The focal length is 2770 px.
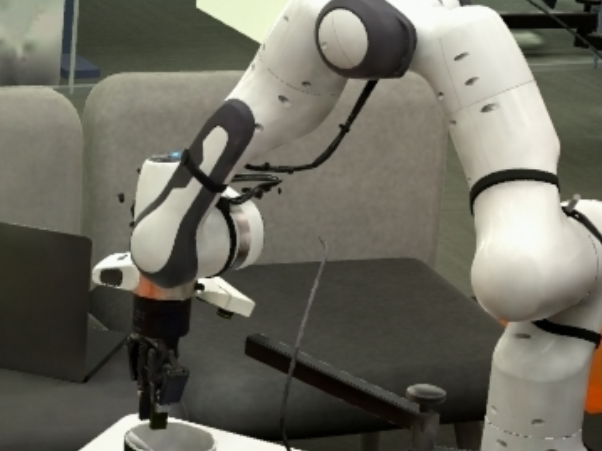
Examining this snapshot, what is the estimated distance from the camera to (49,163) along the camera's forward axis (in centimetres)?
478.2

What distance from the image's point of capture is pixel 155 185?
134.01 inches

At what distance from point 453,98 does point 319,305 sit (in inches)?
72.52

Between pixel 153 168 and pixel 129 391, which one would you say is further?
pixel 129 391

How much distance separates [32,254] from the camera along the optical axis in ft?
14.30

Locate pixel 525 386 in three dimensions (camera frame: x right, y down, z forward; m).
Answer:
(0.250, 0.179, 3.097)

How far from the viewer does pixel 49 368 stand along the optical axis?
14.496 feet

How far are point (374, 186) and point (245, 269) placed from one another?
0.29 metres

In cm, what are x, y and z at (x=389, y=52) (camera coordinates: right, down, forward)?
(9.8, -19.1, 307.1)

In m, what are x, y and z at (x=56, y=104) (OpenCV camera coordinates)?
(-0.423, -0.208, 4.782)

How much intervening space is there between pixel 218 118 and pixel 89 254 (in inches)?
44.42

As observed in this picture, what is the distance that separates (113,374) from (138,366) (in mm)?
955

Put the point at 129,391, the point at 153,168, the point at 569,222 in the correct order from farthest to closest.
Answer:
the point at 129,391 → the point at 153,168 → the point at 569,222

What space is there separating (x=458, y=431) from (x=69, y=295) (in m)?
0.83

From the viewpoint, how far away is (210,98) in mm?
4959

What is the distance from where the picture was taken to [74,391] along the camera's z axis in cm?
438.7

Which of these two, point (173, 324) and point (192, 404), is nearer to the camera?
point (173, 324)

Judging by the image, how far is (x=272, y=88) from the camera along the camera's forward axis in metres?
3.22

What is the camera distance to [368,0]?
3075mm

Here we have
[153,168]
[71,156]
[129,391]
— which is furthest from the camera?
[71,156]

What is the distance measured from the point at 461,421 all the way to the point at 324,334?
0.28 m

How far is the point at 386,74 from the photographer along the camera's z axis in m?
3.10

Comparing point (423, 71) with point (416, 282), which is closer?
point (423, 71)
